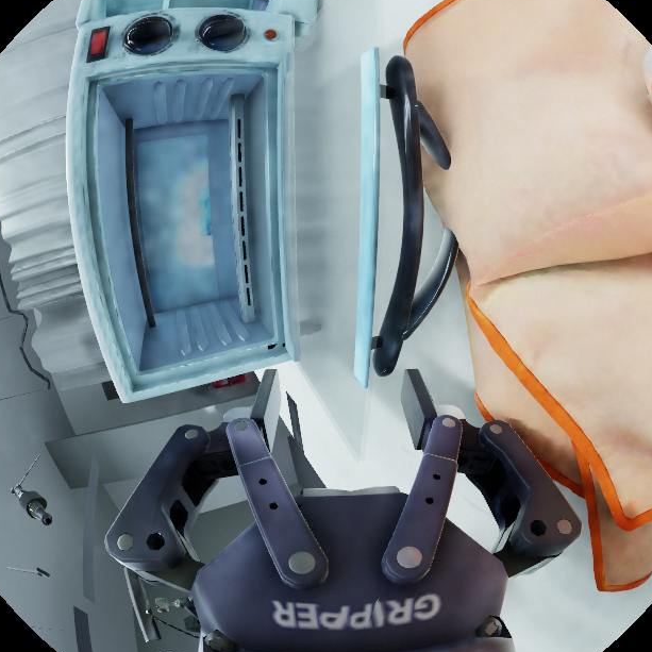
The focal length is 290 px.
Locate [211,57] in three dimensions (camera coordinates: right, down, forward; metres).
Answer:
(-0.084, -0.194, 0.138)

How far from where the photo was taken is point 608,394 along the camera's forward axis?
5.3 cm

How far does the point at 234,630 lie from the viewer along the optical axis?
0.038 m

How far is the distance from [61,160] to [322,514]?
2.020 m

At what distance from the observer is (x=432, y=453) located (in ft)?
0.283

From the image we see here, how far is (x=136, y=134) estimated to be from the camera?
249 millimetres

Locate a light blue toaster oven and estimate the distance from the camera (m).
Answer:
[241, 264], 0.284 m

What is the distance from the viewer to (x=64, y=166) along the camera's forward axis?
3.387 feet

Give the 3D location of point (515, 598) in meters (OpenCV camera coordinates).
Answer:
(0.128, 0.186, 0.107)

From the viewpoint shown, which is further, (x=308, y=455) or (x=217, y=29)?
(x=308, y=455)

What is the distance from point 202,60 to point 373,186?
185 mm

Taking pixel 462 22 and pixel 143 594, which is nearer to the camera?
pixel 462 22

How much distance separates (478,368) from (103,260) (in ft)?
0.810

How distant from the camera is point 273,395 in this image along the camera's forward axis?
13.0 centimetres

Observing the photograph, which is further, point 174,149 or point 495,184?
point 174,149

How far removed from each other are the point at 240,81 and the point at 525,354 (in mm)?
278

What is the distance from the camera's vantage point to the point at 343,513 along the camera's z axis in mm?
71

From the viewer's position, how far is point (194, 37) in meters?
0.123
